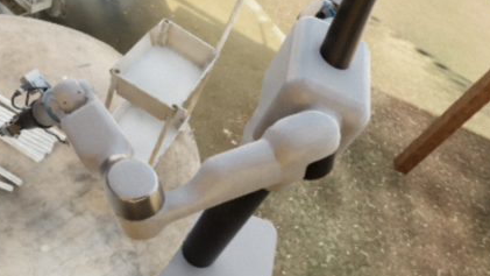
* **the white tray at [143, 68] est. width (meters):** 0.19
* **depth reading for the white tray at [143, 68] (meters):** 1.27
